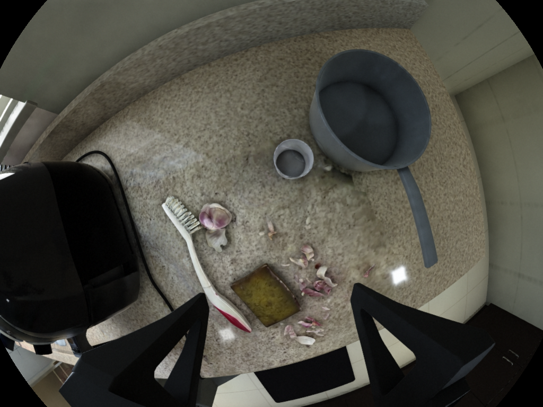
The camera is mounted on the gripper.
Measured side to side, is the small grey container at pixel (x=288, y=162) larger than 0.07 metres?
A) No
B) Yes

A

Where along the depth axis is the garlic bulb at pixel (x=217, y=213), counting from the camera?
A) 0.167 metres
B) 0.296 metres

B

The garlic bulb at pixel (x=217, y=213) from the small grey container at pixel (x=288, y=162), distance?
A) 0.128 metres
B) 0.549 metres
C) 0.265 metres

A

